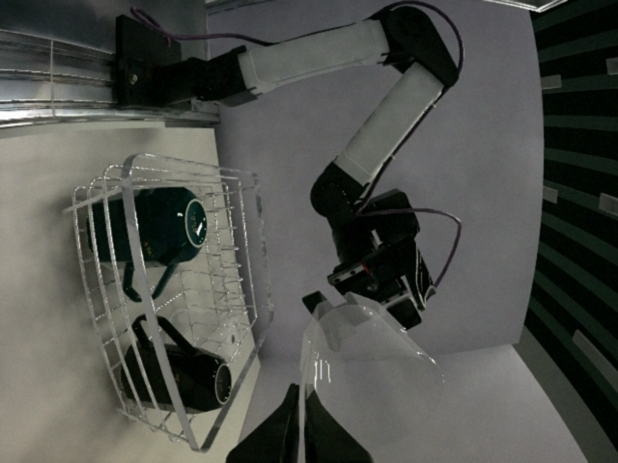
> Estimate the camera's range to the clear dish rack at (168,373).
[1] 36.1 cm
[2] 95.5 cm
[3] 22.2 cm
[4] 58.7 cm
[3] 22.2 cm
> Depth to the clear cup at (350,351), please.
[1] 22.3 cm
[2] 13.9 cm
[2] 13.9 cm
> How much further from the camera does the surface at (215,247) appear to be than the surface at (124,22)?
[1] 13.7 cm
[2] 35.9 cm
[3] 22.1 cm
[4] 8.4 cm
[2] 35.9 cm
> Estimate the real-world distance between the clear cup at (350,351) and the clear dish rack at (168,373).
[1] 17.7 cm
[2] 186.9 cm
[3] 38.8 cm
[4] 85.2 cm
[1] 17.7 cm
